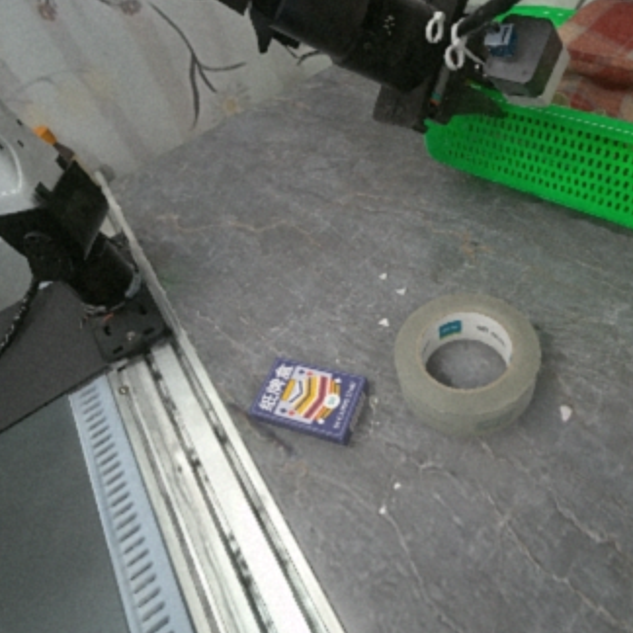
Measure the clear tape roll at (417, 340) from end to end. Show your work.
Real span ≈ 12.2 cm
Endpoints: (467, 293), (467, 437)
Apparent span = 437 − 293 = 144 px
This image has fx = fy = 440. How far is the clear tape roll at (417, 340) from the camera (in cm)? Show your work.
Distance = focal length × real span ÷ apparent span = 440 × 12.2 ÷ 144 = 37.3 cm
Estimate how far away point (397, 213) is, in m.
0.52
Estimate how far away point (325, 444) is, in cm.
37.8
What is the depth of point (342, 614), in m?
0.31
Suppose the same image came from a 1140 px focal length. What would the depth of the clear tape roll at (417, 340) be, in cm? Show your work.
Distance = focal length × real span ÷ apparent span = 1140 × 12.2 ÷ 144 = 96.6 cm
